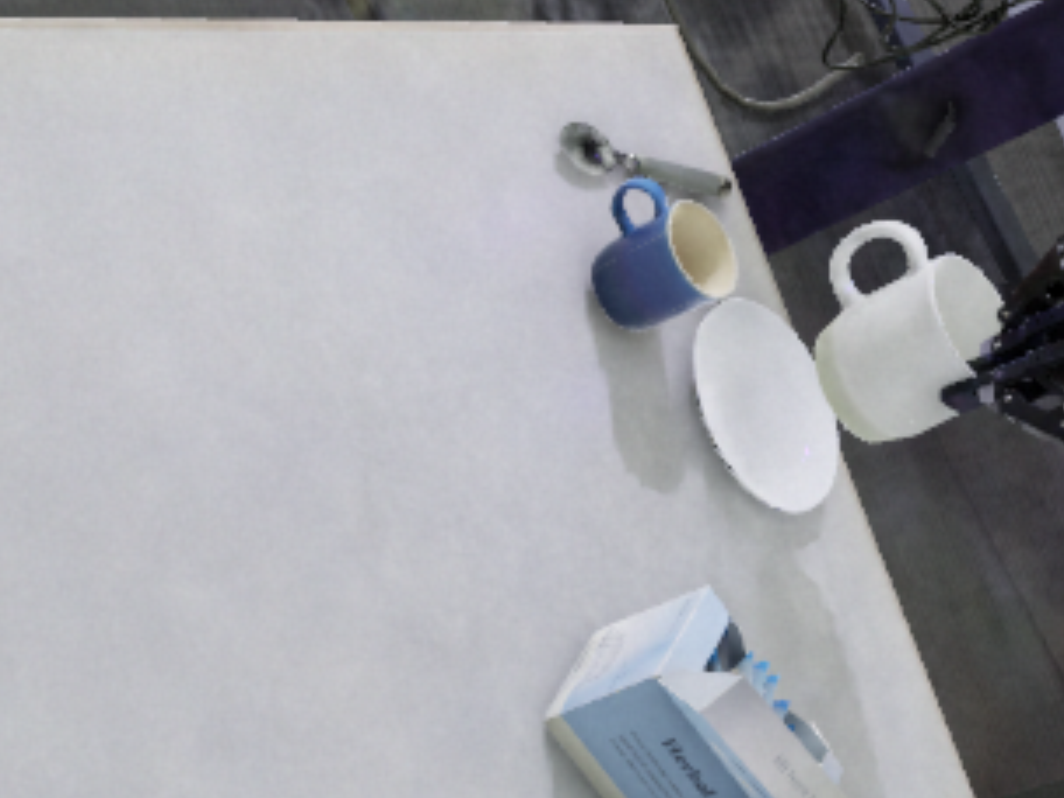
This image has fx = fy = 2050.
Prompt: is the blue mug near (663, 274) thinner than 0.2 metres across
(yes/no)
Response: yes

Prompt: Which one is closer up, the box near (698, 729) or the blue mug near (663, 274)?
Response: the box

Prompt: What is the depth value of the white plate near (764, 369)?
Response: around 1.315 metres

